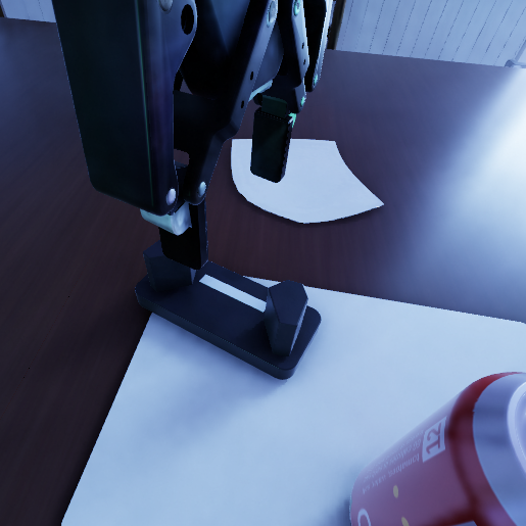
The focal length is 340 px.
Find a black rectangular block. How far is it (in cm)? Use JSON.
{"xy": [243, 313], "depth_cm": 24.9}
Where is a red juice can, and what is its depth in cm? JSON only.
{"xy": [490, 504], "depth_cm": 8.6}
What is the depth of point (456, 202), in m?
0.398
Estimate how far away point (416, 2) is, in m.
1.132
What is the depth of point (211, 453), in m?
0.200
